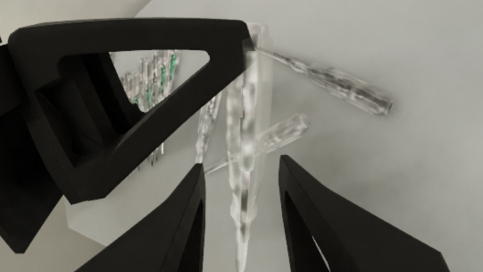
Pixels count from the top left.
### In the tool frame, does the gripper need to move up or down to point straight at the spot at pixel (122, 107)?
up

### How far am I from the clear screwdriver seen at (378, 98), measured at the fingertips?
0.110 metres

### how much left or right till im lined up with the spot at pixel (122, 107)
left 0.051 metres

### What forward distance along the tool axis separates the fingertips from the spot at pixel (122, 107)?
0.014 metres

